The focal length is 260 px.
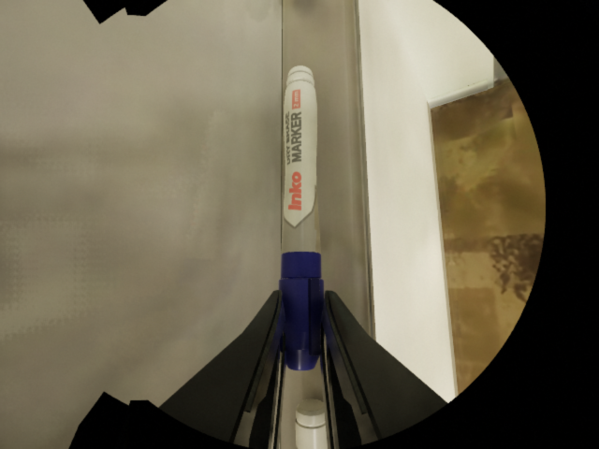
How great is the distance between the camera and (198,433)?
1.4 centimetres

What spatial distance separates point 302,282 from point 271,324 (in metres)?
0.03

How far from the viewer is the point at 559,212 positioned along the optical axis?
0.01 meters

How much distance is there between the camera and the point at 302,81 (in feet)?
0.42

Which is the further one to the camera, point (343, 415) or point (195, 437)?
point (343, 415)

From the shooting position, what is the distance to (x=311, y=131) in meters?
0.12

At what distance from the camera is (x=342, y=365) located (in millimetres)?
61

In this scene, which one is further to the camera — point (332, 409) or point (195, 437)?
point (332, 409)

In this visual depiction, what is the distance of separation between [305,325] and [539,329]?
91 mm

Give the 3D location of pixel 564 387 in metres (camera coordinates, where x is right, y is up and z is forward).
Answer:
(0.013, -0.008, 0.013)

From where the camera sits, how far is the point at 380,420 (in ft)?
0.14

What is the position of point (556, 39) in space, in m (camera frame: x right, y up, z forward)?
(0.012, 0.009, 0.012)

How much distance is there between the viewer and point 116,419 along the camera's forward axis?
13 mm

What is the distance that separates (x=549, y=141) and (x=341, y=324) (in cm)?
7.3

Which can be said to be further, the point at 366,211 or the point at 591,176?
the point at 366,211

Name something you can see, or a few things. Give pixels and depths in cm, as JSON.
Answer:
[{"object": "marker", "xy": [297, 182], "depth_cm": 11.4}]

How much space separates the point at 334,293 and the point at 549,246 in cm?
9.3

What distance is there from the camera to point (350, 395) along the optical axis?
53 millimetres
